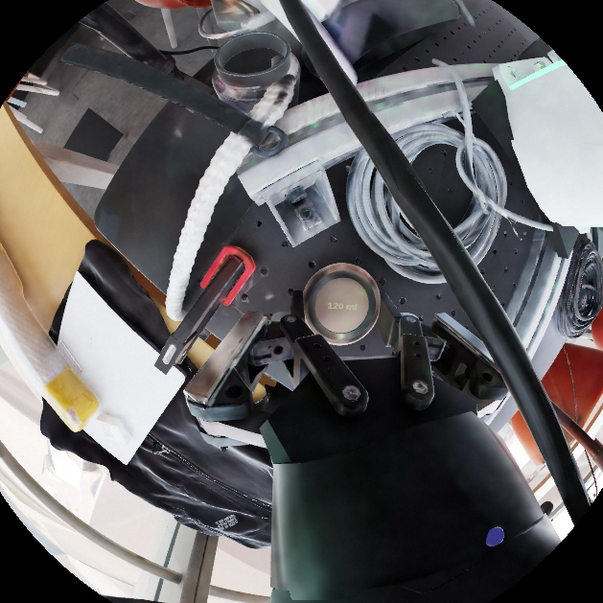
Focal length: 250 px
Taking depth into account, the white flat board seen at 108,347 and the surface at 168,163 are 0.23 meters apart.
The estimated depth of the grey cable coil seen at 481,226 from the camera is 0.15 meters.
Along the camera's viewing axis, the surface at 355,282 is 0.15 meters out.
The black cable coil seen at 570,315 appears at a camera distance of 0.18 meters.
